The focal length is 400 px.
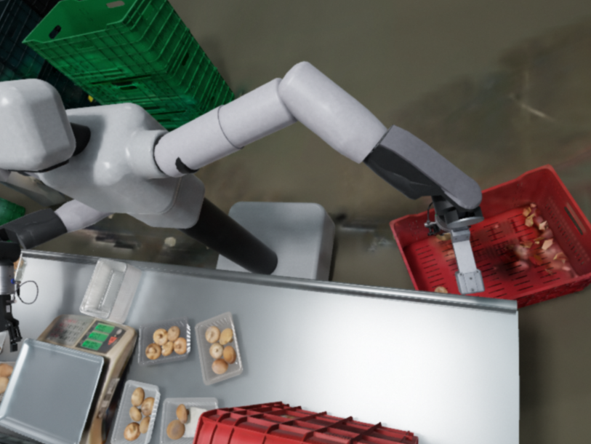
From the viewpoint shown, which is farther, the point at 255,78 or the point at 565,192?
the point at 255,78

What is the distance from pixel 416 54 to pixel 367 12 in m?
0.471

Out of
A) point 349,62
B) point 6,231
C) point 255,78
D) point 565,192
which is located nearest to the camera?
point 6,231

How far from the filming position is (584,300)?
5.009 feet

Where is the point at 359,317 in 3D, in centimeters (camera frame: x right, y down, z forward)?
(16.0, 24.1, 101.6)

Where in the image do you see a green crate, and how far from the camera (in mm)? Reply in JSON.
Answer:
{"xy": [150, 46], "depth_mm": 1706}

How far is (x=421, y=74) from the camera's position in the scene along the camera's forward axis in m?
2.105

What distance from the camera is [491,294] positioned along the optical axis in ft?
5.338

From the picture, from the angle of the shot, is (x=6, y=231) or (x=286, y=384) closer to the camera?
(x=286, y=384)

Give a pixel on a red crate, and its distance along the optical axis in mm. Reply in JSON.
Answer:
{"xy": [544, 177], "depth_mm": 1476}

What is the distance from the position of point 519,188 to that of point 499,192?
0.263ft

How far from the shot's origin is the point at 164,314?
1208 millimetres

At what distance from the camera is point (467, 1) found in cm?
217.2

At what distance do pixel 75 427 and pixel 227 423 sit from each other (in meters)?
0.658

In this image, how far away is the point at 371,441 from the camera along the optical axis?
68.3 centimetres

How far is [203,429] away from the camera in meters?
0.650

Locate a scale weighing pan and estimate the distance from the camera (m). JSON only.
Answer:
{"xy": [38, 403], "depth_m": 1.118}

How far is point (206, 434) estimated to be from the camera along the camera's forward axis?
0.645m

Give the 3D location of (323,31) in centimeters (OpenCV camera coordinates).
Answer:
(17.1, -116.5, 244.5)

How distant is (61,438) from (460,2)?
259.0cm
